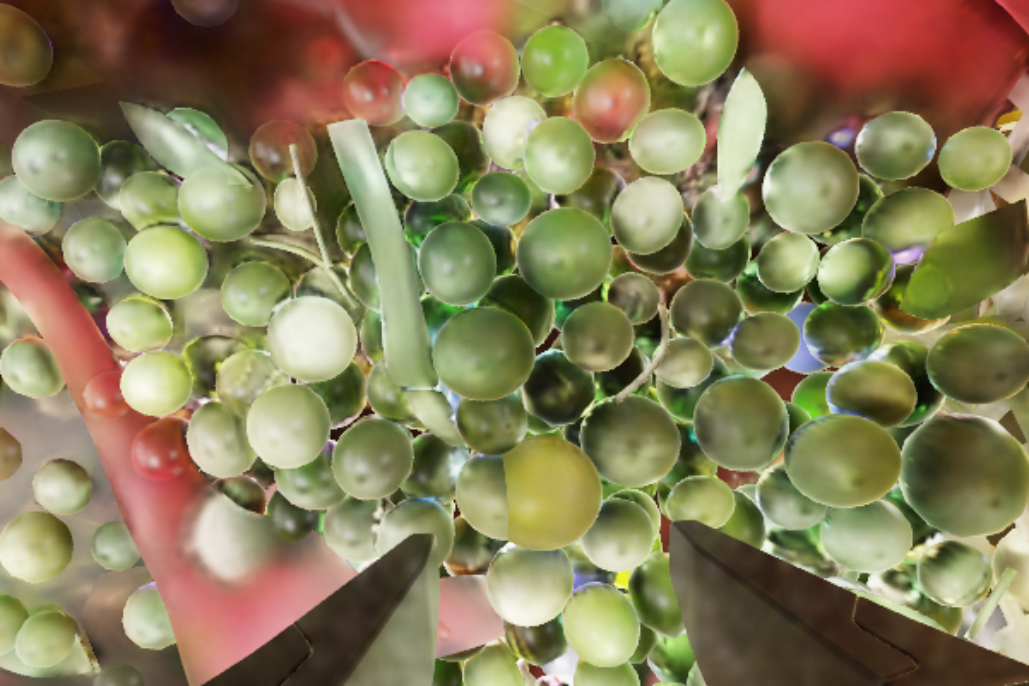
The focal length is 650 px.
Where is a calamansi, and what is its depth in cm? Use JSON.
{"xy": [524, 597], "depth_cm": 15.1}
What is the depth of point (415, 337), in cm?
15.3
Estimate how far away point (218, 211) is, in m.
0.160
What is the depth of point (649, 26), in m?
0.162
